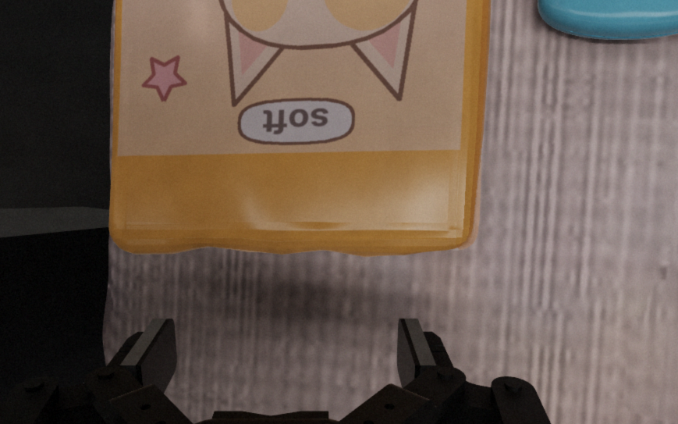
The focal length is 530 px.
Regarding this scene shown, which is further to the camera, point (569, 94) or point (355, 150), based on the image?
point (569, 94)

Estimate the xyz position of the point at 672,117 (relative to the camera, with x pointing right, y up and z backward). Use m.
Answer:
(0.147, 0.042, -0.241)

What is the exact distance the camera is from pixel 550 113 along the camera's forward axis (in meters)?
0.248

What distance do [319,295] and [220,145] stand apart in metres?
0.102

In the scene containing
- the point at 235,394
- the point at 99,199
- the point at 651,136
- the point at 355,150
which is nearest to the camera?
the point at 355,150

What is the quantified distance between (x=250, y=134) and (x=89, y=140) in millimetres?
793

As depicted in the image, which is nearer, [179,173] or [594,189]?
[179,173]

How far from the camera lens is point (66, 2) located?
2.876 ft

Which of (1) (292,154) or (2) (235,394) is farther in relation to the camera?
(2) (235,394)

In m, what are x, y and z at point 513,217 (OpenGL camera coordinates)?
(0.081, -0.003, -0.251)

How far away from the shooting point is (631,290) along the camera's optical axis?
245 millimetres

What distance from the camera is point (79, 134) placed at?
2.888 feet

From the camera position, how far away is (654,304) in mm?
244

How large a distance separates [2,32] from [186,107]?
90.9cm

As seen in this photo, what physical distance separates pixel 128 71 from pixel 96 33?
78.5 cm

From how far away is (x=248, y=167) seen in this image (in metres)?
0.191

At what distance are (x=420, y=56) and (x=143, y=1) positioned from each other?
10.4 cm

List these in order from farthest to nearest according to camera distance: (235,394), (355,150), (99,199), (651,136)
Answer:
1. (99,199)
2. (235,394)
3. (651,136)
4. (355,150)

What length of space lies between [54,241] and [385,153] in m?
0.328

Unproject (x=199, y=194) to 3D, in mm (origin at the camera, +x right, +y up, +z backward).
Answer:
(-52, 7, -195)

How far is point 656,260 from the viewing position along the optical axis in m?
0.243

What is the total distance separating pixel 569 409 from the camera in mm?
250

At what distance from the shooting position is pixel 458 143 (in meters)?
0.183
